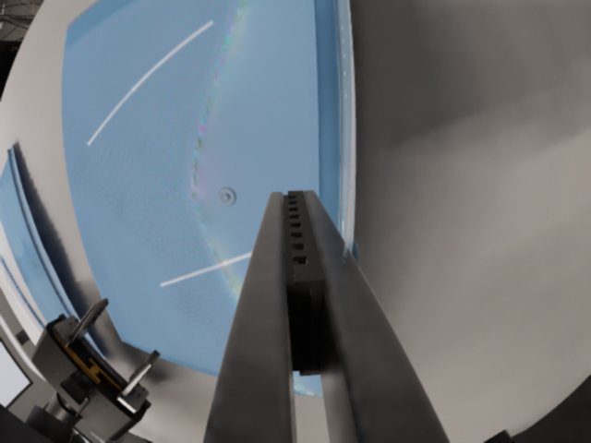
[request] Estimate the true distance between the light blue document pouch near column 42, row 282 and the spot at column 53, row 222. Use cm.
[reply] 16.9 centimetres
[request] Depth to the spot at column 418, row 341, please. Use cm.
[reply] 14.4 centimetres
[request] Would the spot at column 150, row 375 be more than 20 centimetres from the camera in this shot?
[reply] Yes
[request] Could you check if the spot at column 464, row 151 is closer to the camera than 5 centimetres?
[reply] No
